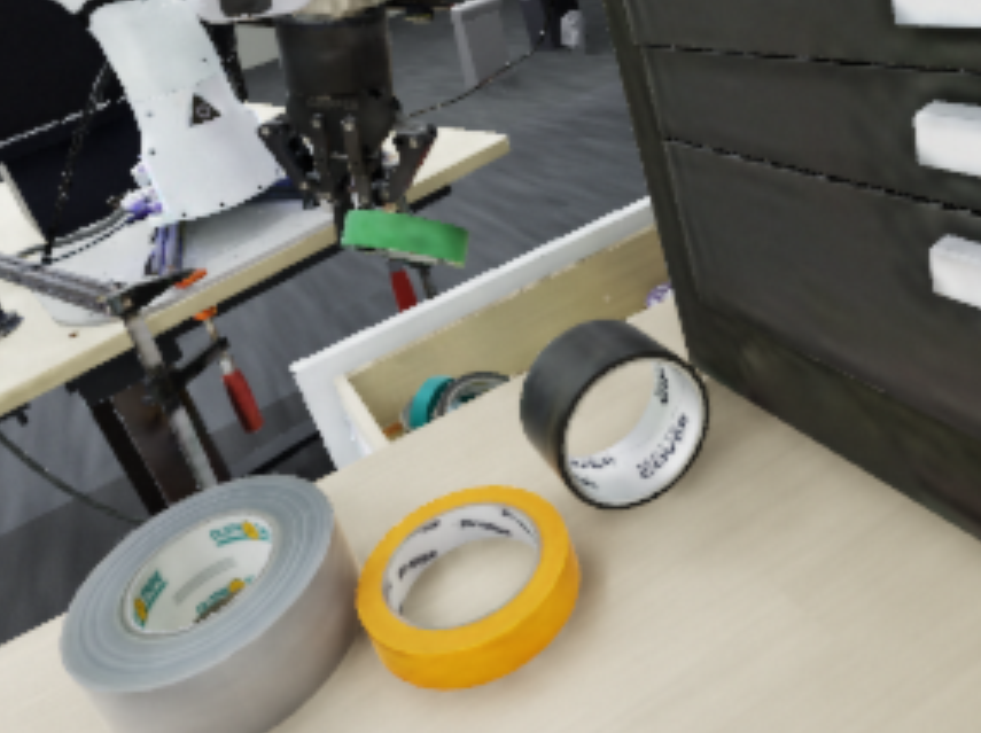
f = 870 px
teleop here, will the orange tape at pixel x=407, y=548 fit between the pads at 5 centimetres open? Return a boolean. False
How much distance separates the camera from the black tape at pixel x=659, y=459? 47.1 centimetres.
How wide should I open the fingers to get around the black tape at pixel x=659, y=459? 9.9 centimetres.
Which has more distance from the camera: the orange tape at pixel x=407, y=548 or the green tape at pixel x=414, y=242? The green tape.
